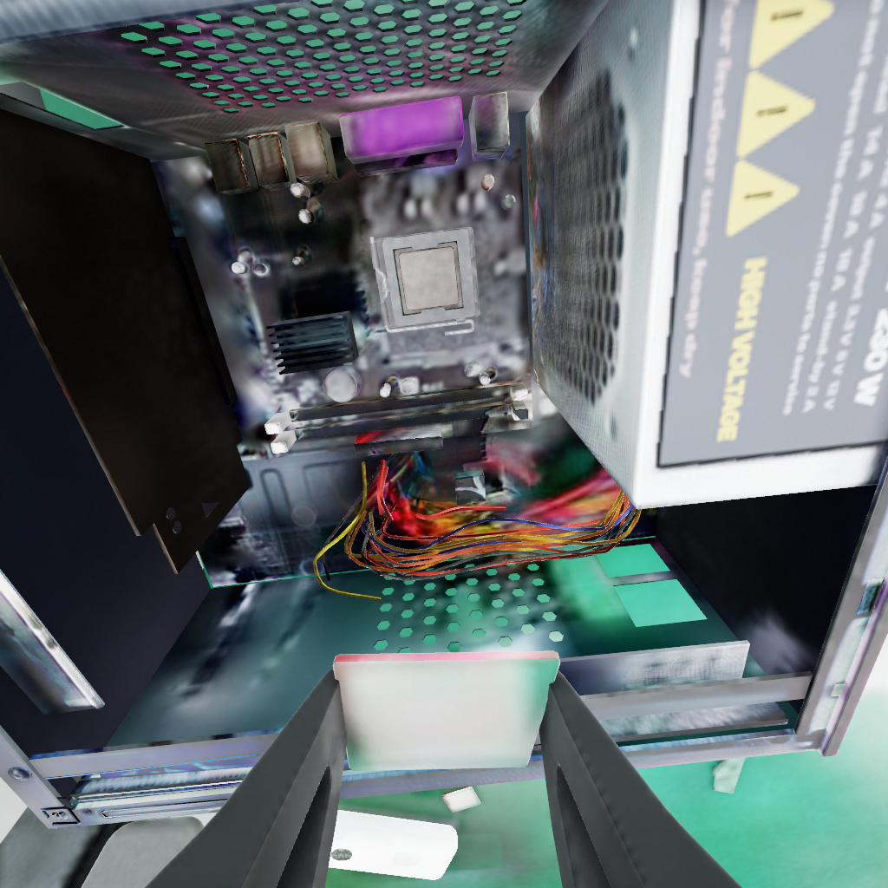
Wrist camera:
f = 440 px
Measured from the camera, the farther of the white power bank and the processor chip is the white power bank.
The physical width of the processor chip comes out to 34 mm.
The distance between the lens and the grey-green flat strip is 472 mm.
